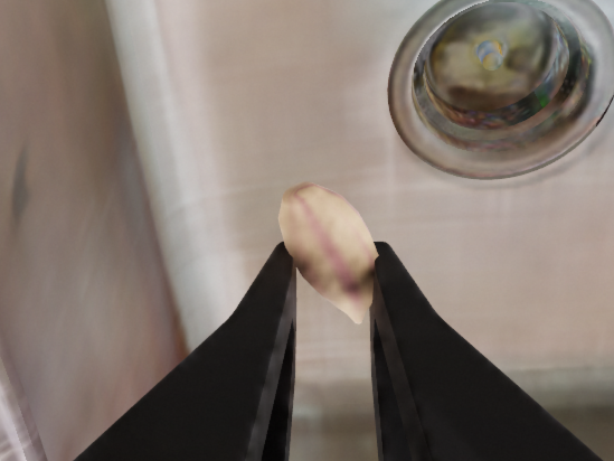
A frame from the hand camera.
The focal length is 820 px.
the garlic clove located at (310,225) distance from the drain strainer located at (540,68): 0.31 m
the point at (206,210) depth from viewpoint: 0.41 m
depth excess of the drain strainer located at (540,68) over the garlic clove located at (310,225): 0.28 m
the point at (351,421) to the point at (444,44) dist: 0.22 m
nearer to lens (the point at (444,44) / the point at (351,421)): the point at (444,44)
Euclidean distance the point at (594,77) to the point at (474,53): 0.06 m
